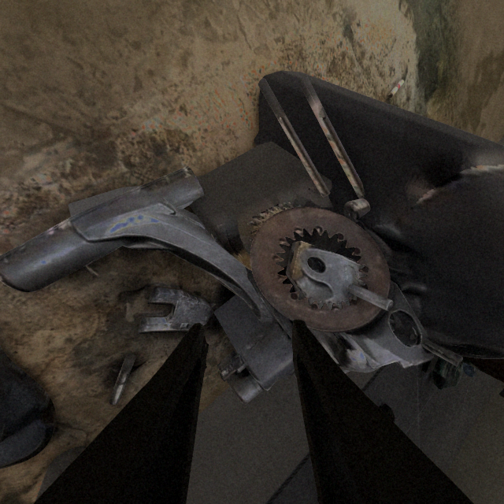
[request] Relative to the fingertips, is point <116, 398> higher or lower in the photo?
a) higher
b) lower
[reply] b
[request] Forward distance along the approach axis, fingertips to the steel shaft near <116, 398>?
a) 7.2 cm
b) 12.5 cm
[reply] a
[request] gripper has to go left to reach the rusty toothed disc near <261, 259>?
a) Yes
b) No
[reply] b
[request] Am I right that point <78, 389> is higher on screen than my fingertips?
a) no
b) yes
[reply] a
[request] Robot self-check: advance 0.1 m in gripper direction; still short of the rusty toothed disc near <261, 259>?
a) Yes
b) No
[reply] b
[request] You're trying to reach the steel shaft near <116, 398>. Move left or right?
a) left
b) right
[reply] a
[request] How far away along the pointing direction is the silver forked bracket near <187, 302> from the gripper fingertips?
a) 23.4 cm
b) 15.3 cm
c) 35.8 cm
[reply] b
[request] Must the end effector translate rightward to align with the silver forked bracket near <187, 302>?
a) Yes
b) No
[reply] b
